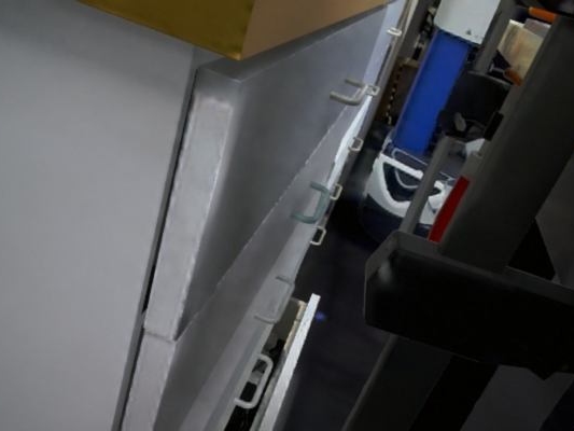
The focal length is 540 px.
From the viewpoint of this photo, the point at [443, 332] is 16.1cm away.
The distance from the camera to the point at [347, 381] minus the distance to the point at [231, 154] comes out to 107.7cm.
Looking through the camera, the point at [364, 251] is about 193.4cm away.
Checking the point at [192, 194] against the point at [208, 369], the one with less depth is the point at [192, 194].
From the lens, the point at [231, 61] is about 23.6cm away.
